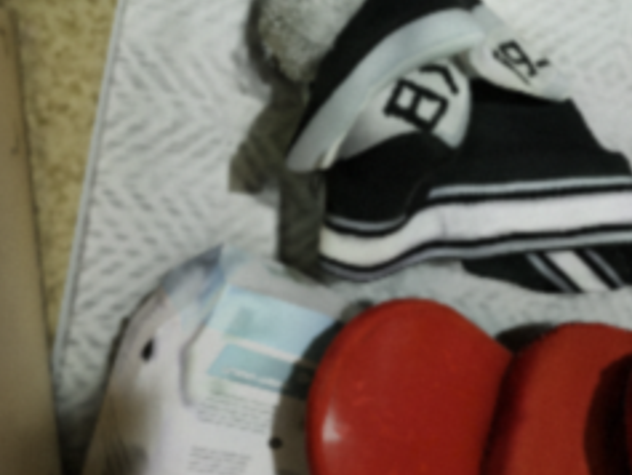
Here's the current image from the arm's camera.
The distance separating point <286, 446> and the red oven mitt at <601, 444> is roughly 14.7 cm.
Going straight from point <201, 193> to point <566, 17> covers 20.6 cm.
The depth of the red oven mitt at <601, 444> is 36.1 cm.
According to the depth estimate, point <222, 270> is 36.3 cm from the camera.
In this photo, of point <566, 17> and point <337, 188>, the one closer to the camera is point <337, 188>.
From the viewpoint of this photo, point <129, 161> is 38.8 cm away.
